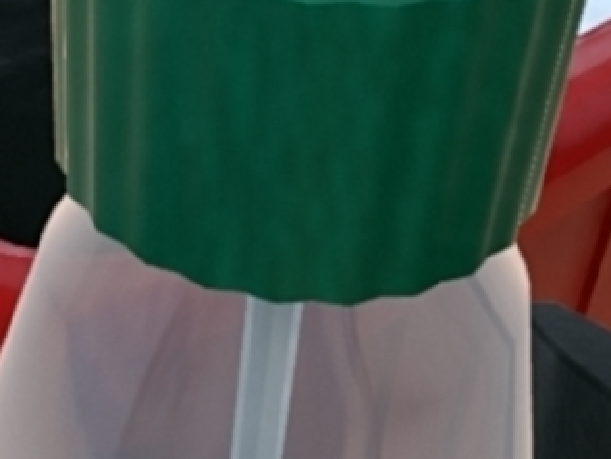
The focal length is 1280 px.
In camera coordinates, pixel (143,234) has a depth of 2.9 in.
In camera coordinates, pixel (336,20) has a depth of 2.5 in.
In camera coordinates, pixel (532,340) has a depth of 4.2 in.
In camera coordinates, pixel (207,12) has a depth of 2.5 in.
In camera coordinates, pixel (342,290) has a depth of 2.9 in.
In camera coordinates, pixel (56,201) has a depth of 13.8 in.
